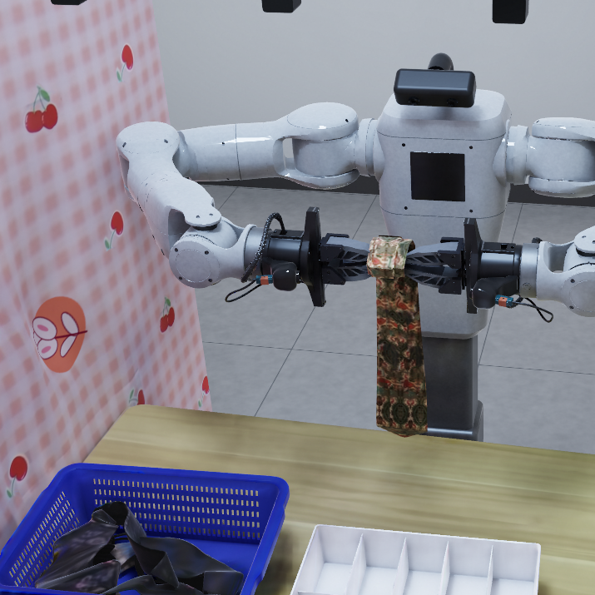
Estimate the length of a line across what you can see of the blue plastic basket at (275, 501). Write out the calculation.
Physical span ~ 36.2 cm
Opposite edges: (6, 542), (269, 561)
Span in the image = sqrt((269 - 6)**2 + (561 - 542)**2) = 264 px
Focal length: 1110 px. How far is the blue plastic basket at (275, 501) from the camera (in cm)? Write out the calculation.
Distance from the camera = focal length * physical span / span in the image = 1110 * 36.2 / 264 = 152.2 cm
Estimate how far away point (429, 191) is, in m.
1.794
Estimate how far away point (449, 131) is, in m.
1.740
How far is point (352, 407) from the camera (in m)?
3.230
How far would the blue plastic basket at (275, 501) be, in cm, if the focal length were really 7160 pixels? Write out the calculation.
Distance from the camera = focal length * physical span / span in the image = 7160 * 36.2 / 264 = 981.8 cm
